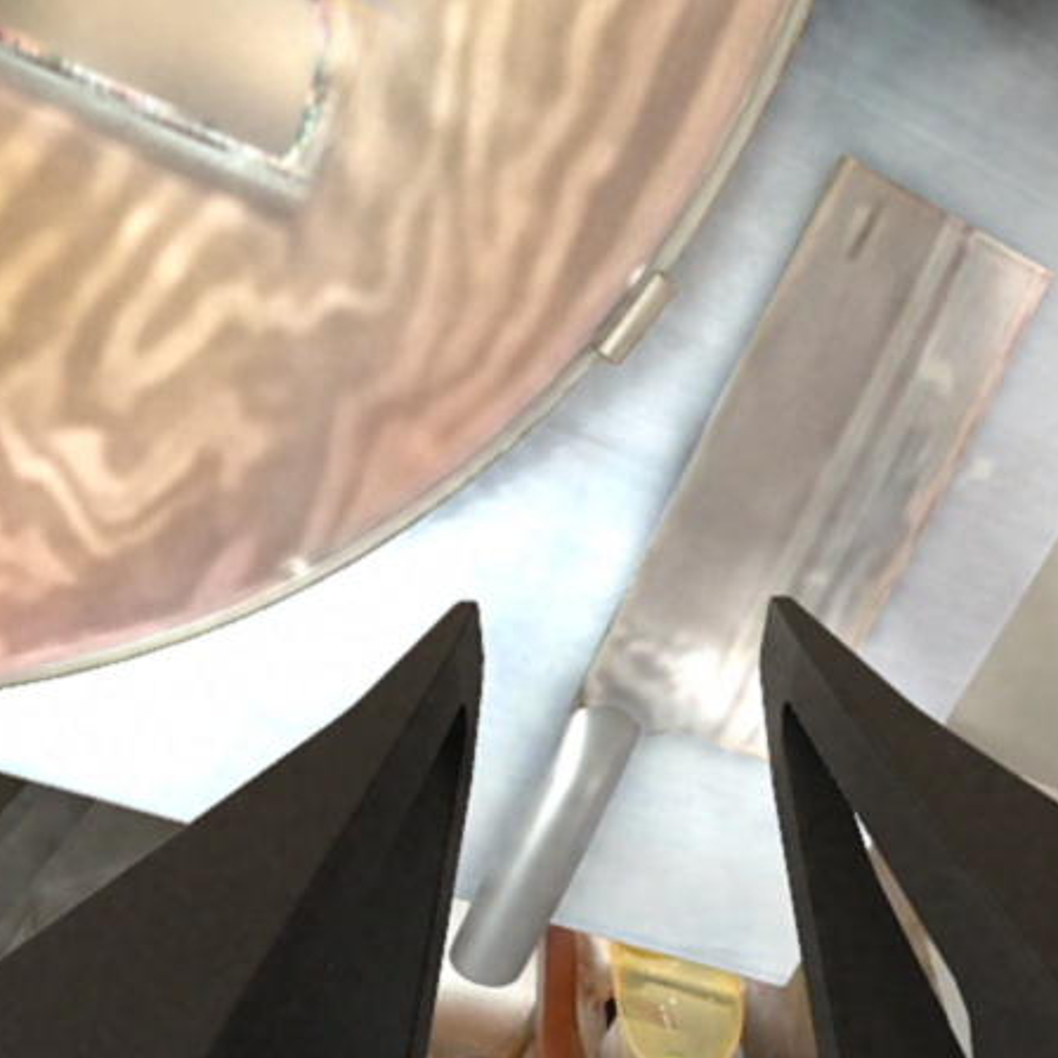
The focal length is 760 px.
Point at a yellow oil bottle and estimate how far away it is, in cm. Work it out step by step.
Pixel: (683, 1014)
Endpoints: (621, 1028), (743, 1011)
Apparent size = sqrt((743 - 621)**2 + (1028 - 1011)**2) = 123 px
Real size ~ 16.6 cm
Depth = focal length * real size / apparent size = 760 * 16.6 / 123 = 102.6 cm
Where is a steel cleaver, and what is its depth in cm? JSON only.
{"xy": [851, 381], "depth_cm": 25.7}
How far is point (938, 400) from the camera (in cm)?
26.5
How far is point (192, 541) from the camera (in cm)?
18.0
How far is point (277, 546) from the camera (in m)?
0.18
